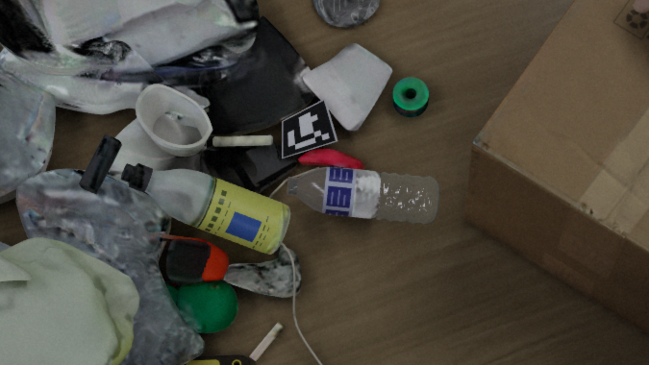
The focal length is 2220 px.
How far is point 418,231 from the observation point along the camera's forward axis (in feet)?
8.852

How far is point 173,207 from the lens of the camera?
2.617 metres

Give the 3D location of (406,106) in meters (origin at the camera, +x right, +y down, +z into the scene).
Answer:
(0.101, -0.094, 2.730)

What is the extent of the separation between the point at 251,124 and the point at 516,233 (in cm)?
35.8

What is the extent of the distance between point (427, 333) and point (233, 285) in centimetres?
24.2

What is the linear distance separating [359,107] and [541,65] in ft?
1.055

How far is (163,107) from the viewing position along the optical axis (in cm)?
271.0

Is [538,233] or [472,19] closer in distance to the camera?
[538,233]

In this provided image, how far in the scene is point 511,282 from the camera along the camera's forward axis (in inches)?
105.18

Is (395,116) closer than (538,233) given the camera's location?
No

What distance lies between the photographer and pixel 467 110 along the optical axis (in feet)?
9.030

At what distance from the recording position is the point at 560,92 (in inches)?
97.51

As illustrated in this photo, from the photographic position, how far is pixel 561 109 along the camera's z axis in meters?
2.469

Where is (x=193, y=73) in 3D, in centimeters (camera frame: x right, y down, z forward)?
(-16.1, -13.4, 272.8)

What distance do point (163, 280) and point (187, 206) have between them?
9.6cm

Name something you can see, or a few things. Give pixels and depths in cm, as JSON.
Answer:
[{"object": "white block", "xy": [362, 81], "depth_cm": 274.6}, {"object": "white cup", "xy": [162, 97], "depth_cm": 269.2}, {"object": "yellow container", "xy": [262, 227], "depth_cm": 262.9}]

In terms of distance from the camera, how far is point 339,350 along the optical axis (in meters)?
2.647
